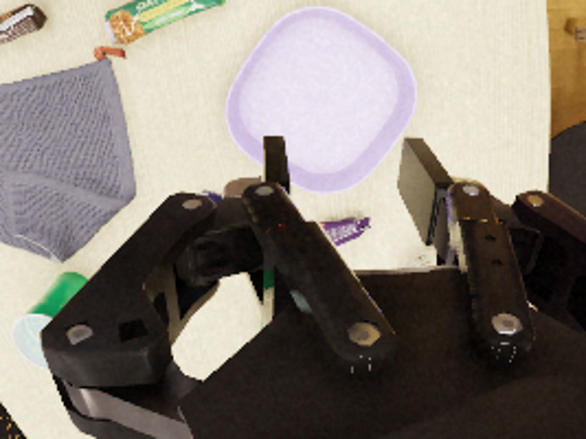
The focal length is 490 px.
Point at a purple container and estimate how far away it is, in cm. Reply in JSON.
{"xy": [347, 75], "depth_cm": 50.9}
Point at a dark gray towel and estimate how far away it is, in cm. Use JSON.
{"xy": [42, 130], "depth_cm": 52.6}
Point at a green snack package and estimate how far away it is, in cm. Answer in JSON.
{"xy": [143, 16], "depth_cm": 46.1}
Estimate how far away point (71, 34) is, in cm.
49.0
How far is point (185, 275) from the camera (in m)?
0.121
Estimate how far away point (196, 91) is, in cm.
51.8
